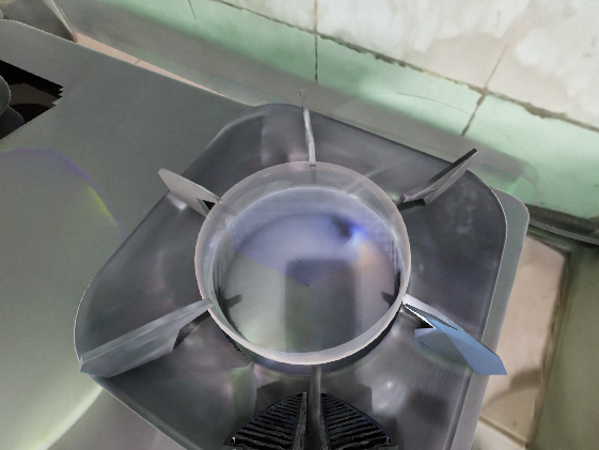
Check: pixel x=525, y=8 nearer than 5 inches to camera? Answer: No.
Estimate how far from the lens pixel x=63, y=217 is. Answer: Roughly 11.9 inches.
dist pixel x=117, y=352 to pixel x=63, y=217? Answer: Roughly 7.5 inches.
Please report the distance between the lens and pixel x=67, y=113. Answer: Roughly 14.8 inches.
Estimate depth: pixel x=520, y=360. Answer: Roughly 15.0 inches.
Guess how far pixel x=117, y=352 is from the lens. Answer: Roughly 6.6 inches.
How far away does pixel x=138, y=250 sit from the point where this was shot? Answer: Roughly 8.8 inches.
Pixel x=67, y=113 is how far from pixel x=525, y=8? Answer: Roughly 17.9 inches.
